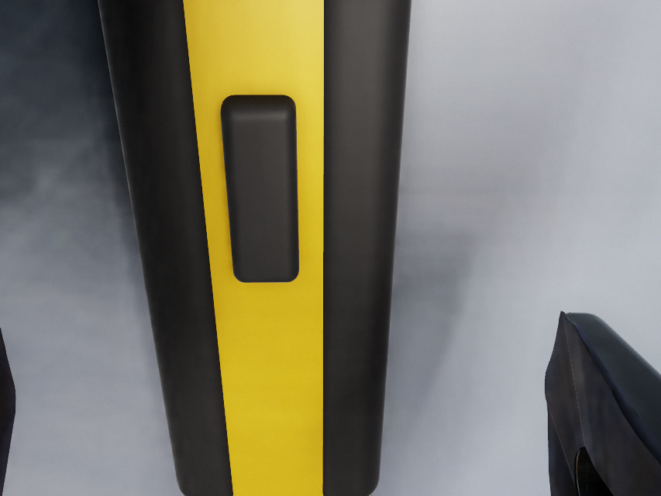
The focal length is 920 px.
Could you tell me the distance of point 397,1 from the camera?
0.300ft

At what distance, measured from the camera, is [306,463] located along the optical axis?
13.8 centimetres

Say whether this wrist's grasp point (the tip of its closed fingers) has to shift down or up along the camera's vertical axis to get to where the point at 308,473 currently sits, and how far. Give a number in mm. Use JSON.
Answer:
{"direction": "down", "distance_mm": 21}

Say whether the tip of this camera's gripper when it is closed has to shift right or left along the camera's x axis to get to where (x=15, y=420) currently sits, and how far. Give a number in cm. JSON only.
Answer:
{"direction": "left", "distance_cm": 4.9}

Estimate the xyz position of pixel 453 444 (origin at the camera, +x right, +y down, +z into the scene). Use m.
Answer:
(0.022, 0.035, 0.166)

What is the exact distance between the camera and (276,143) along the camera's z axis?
9.8 cm

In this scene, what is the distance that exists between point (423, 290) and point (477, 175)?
2.2 centimetres

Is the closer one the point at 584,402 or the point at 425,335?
the point at 584,402

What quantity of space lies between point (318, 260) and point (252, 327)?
0.014 meters

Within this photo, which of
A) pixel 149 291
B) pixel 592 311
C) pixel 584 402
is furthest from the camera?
pixel 592 311

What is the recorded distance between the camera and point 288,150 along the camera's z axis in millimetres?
99

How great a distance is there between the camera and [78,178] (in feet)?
0.416

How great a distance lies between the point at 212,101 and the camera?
9.8 centimetres

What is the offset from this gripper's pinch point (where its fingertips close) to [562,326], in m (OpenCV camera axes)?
(0.031, -0.005, -0.004)

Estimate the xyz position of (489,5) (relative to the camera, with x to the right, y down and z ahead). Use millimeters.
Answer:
(19, -29, 112)

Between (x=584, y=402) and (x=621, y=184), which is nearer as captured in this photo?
(x=584, y=402)

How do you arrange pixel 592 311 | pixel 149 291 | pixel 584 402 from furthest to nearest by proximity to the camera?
pixel 592 311, pixel 149 291, pixel 584 402

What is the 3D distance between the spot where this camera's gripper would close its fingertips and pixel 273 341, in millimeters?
16

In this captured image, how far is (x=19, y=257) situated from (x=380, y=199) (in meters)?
0.060

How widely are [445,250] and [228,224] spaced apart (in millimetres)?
40

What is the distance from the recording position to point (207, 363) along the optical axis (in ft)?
0.404

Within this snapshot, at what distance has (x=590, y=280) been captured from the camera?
0.462 feet

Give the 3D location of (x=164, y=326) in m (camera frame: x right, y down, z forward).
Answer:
(-0.021, 0.010, 0.119)

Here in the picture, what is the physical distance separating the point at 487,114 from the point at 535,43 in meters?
0.011

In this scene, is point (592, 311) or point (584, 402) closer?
point (584, 402)

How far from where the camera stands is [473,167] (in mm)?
127
